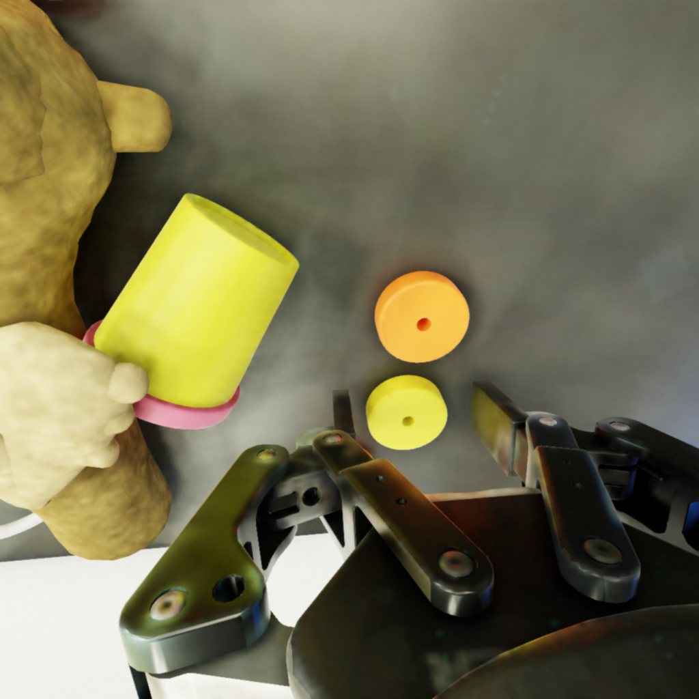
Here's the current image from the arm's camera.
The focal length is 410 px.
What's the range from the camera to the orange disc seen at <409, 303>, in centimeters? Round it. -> Around 14 cm
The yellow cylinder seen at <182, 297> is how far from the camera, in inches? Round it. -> Around 4 in
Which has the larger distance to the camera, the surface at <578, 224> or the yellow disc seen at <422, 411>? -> The yellow disc seen at <422, 411>
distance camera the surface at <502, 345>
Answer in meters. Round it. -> Around 0.17 m
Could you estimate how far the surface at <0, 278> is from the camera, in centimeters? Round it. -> Around 10 cm
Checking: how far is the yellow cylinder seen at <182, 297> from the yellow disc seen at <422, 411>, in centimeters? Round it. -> Around 11 cm
